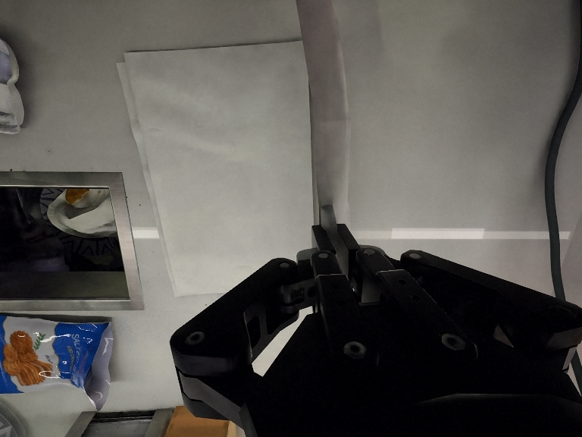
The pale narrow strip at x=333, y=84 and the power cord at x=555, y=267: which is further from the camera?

The power cord.

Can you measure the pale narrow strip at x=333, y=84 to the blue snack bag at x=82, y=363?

Around 0.447 meters.

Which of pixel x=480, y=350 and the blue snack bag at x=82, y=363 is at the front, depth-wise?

Pixel x=480, y=350.

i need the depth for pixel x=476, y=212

Around 0.345 meters.

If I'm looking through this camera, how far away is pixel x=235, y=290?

Around 0.101 meters.

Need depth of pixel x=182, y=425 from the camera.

Around 0.402 meters.

